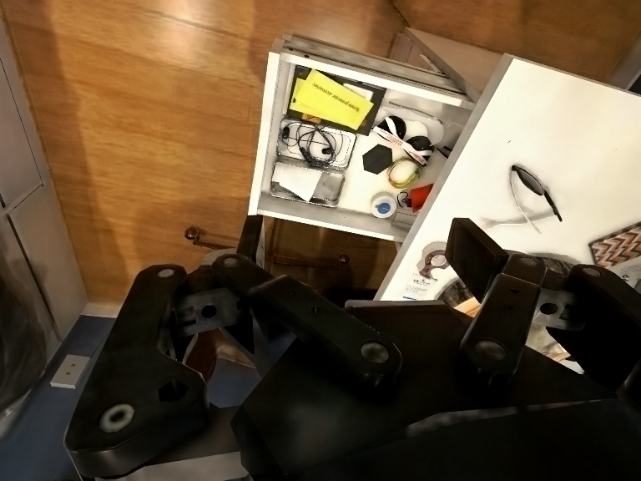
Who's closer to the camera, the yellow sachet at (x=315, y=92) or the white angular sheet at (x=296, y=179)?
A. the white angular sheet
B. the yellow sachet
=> B.
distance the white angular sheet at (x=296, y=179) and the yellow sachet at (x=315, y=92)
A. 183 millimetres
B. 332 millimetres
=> A.
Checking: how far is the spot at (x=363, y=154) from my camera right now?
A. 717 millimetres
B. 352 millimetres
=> A.
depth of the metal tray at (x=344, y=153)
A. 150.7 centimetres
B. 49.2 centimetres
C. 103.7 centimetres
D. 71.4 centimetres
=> D.
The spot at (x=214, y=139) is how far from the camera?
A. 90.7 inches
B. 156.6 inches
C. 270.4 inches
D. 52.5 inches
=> D.
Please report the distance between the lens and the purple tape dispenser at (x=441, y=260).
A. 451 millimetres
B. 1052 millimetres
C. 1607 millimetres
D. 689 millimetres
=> D.
